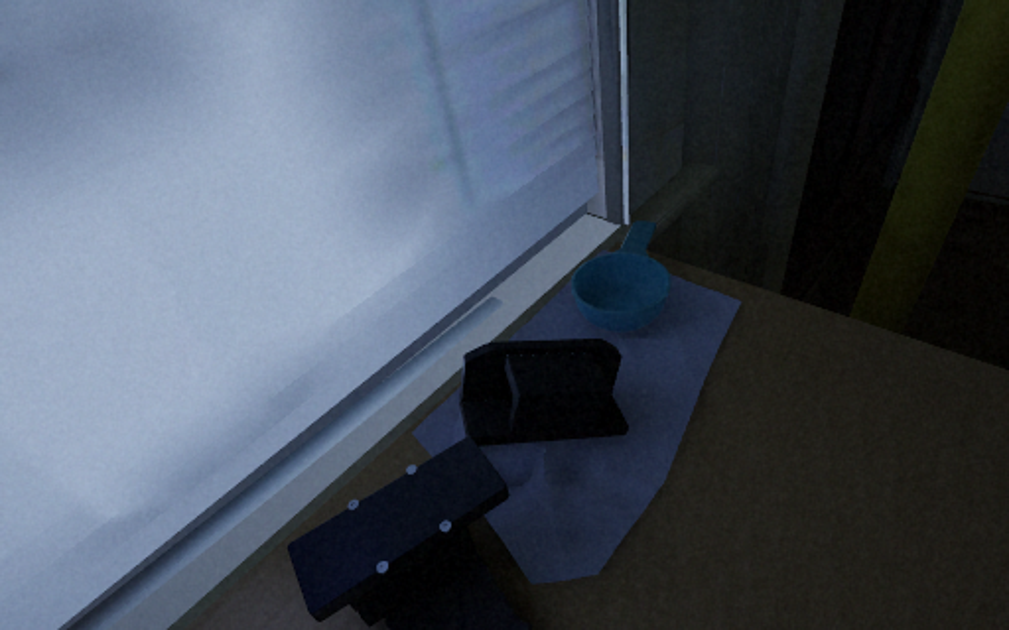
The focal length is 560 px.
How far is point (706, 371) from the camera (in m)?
0.378
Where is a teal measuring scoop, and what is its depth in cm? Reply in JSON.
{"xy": [627, 304], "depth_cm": 43.7}
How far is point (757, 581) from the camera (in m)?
0.278
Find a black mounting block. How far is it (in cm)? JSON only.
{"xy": [389, 552], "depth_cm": 25.1}
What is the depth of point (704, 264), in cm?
82.1
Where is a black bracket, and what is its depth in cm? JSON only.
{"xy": [560, 408], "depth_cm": 32.2}
